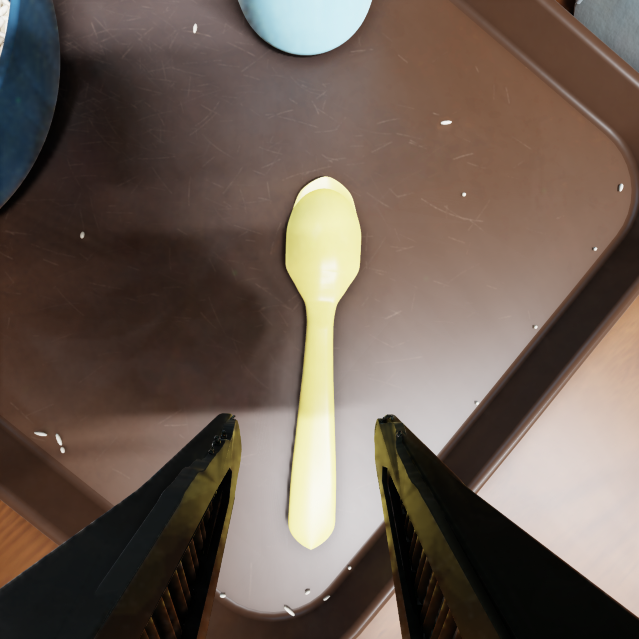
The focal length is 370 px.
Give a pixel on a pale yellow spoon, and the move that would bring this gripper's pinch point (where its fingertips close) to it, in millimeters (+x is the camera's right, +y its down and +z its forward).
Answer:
[330,272], offset (6, -49, 59)

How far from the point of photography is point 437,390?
0.165 metres

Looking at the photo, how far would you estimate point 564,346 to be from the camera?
0.156 metres

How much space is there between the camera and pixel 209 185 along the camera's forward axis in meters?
0.163

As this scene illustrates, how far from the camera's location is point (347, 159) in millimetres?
164

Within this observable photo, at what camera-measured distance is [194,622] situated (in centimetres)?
6.8

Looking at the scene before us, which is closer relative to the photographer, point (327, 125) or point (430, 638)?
point (430, 638)

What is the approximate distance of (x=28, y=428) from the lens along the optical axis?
16.1 cm

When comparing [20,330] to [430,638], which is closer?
[430,638]

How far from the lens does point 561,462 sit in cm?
17.1

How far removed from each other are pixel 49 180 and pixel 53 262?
1.41 inches

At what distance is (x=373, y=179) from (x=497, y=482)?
150 mm

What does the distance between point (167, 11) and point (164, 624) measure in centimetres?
21.6

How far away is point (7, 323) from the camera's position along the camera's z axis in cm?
16.1

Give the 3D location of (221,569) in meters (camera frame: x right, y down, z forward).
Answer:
(-0.044, 0.112, 0.164)

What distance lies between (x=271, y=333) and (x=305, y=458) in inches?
2.21

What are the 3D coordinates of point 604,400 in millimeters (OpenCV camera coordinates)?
(133, 38, 171)
